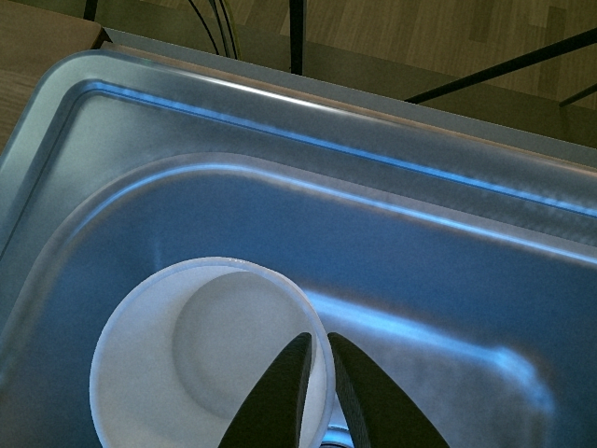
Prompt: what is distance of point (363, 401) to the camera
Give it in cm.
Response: Approx. 11.1cm.

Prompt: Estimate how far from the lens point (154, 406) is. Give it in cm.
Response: Approx. 16.6cm.

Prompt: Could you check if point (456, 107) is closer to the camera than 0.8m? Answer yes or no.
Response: No.

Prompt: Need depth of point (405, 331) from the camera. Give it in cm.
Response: Approx. 35.8cm.

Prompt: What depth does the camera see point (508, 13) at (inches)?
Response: Approx. 52.8in.

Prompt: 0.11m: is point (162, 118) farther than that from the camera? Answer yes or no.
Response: Yes.

